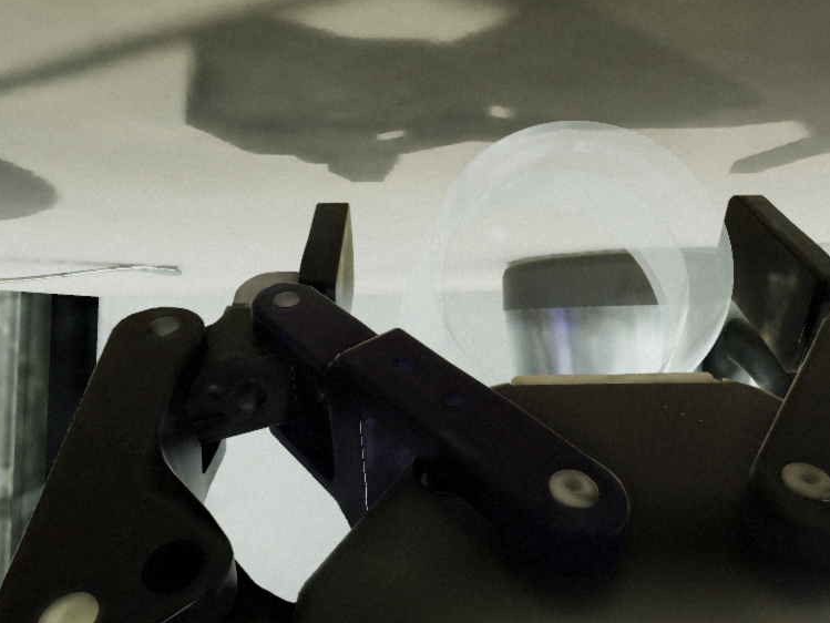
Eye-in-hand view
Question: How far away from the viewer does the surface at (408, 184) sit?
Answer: 174 millimetres

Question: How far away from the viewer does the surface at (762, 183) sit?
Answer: 186 millimetres

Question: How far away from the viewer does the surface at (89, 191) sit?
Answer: 172 millimetres

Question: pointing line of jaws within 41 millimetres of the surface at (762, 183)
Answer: no

